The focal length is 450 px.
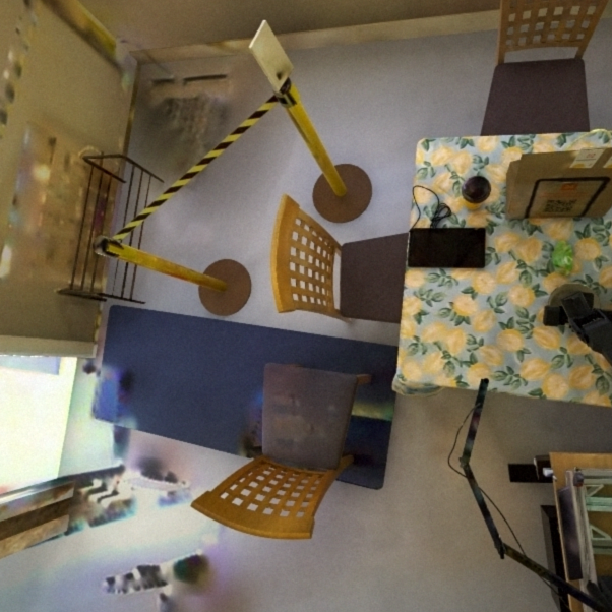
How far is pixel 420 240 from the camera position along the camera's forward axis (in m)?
1.640

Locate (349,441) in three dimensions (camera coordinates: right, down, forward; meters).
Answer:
(0.224, 0.704, 2.362)

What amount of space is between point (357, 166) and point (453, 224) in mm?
1062

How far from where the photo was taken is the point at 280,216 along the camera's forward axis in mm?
1614

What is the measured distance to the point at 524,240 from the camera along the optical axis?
1.546m

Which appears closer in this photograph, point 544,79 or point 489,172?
point 489,172

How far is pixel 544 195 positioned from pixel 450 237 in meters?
0.322

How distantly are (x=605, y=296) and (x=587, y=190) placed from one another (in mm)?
353

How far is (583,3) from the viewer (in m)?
1.650

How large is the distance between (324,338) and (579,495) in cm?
139.1

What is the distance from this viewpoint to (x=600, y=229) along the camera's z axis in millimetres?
1482

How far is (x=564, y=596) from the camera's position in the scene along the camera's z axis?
175.3 cm

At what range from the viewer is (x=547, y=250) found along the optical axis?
59.85 inches

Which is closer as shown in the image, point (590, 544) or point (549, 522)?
point (590, 544)

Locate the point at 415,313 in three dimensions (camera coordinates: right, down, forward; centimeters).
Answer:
(38.9, 2.7, 162.1)

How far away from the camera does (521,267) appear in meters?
1.538

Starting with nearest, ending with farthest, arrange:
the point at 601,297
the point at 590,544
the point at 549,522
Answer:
the point at 590,544 < the point at 601,297 < the point at 549,522
